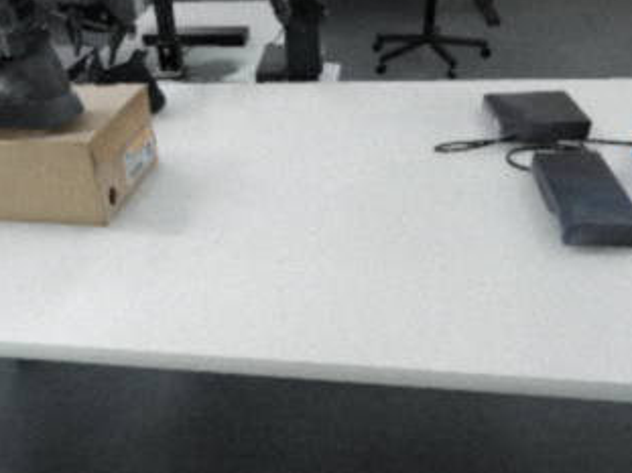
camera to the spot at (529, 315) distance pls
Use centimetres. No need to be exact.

About 70 centimeters.

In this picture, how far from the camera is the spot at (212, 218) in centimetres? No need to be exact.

About 88 centimeters.

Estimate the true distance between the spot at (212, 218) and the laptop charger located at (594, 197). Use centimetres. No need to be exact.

About 49 centimeters.

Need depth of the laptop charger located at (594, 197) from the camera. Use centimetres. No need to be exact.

About 83 centimeters.

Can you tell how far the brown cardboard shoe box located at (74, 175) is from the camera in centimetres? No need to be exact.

About 82 centimeters.

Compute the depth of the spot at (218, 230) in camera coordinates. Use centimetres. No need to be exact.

About 85 centimeters.

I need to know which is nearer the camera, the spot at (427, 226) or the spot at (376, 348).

The spot at (376, 348).

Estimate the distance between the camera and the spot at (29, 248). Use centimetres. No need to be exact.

About 82 centimeters.

